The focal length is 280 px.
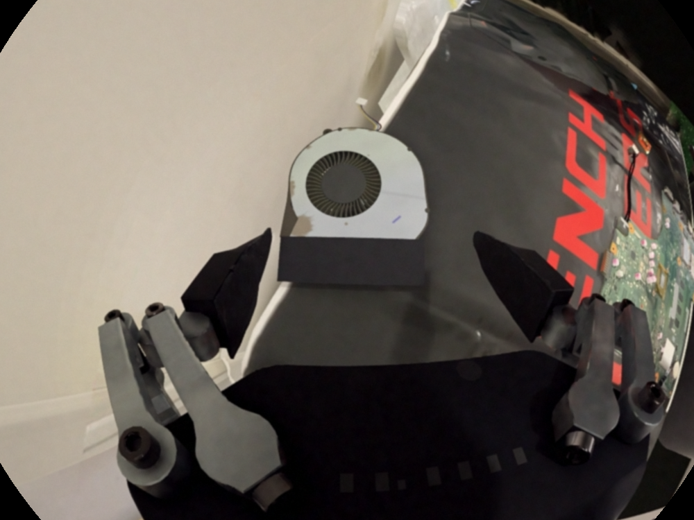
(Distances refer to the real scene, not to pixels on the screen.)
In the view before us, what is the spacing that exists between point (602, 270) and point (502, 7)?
0.34 metres

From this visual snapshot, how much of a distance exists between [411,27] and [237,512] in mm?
323

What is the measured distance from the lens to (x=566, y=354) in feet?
0.21

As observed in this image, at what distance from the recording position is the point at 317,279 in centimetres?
14.8

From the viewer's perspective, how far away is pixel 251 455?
0.085 ft

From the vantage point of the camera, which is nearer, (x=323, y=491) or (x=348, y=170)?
(x=323, y=491)

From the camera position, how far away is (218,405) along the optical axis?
1.26 inches

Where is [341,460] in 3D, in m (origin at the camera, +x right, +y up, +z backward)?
(-0.001, -0.027, -0.031)

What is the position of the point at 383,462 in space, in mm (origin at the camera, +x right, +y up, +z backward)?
(5, -28, -31)

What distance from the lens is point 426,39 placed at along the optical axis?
0.22 meters

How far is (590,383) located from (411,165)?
15.1cm

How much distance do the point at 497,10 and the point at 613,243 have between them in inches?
12.14

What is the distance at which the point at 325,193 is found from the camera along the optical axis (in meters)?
0.16

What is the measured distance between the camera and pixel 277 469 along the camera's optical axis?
25mm

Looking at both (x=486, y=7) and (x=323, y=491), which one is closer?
(x=323, y=491)

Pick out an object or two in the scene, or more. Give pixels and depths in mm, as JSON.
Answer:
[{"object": "grey laptop fan", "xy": [385, 229], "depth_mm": 152}]

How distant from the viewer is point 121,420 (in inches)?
1.02

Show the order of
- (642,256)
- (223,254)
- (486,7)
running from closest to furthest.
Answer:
(223,254) < (642,256) < (486,7)
